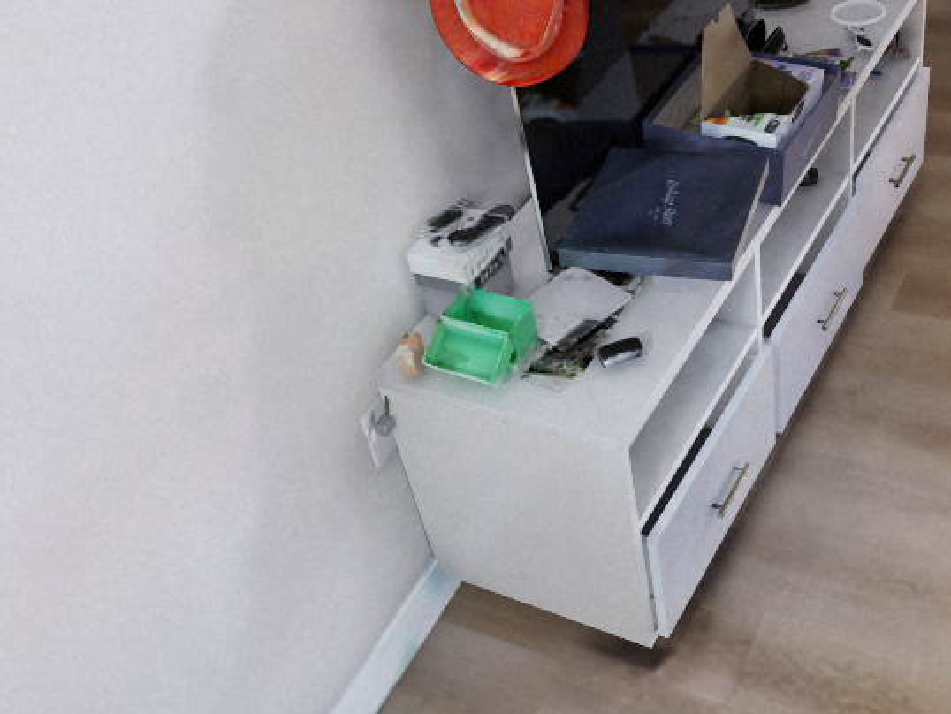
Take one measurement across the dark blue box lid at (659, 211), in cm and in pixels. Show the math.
Real size: about 27.5 cm
Edge pixels: (581, 205), (750, 219)
Size in the image = sqrt((750 - 581)^2 + (219 - 205)^2) = 170 px
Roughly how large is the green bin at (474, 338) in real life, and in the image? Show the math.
Real size: about 16.4 cm
Edge pixels: (436, 322), (535, 350)
Size in the image = sqrt((535 - 436)^2 + (350 - 322)^2) = 103 px
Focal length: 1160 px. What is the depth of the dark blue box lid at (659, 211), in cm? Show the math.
Depth = focal length * real size / size in the image = 1160 * 27.5 / 170 = 187.6 cm
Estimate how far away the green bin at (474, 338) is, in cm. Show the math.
Depth = focal length * real size / size in the image = 1160 * 16.4 / 103 = 184.7 cm
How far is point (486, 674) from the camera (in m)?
2.140
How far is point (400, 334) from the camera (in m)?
1.954
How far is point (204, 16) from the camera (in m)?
1.422
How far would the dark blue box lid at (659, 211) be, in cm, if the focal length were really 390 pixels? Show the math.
Depth = focal length * real size / size in the image = 390 * 27.5 / 170 = 63.1 cm
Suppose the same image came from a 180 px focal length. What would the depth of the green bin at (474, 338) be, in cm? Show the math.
Depth = focal length * real size / size in the image = 180 * 16.4 / 103 = 28.7 cm
